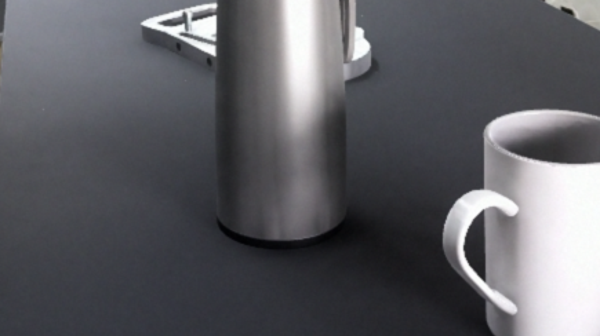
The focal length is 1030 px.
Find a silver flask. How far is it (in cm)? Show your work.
Position in the image: (268, 135)
Endpoints: (215, 86), (344, 86)
Size in pixels = 344 - 215 = 129 px
Actual size ~ 8.9 cm
Depth = focal length * actual size / size in pixels = 1030 * 8.9 / 129 = 71.1 cm
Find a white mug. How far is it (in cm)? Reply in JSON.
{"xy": [541, 234], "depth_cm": 56.2}
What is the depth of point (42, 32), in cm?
123.0
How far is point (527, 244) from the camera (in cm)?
56.9
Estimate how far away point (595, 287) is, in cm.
57.7
